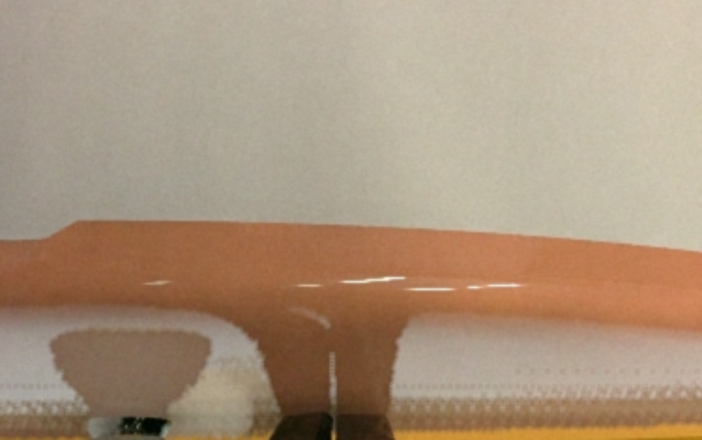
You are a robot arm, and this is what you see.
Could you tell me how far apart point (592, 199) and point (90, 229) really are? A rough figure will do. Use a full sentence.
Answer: Point (90, 229) lies at a distance from point (592, 199) of about 0.04 metres.
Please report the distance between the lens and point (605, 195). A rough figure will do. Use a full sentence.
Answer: Point (605, 195) is at a depth of 0.11 metres.
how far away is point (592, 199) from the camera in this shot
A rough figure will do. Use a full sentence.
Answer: Point (592, 199) sits 0.11 metres from the camera.
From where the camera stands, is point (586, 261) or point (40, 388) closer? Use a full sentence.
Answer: Looking at point (586, 261) and point (40, 388), the camera sits closer to point (586, 261).
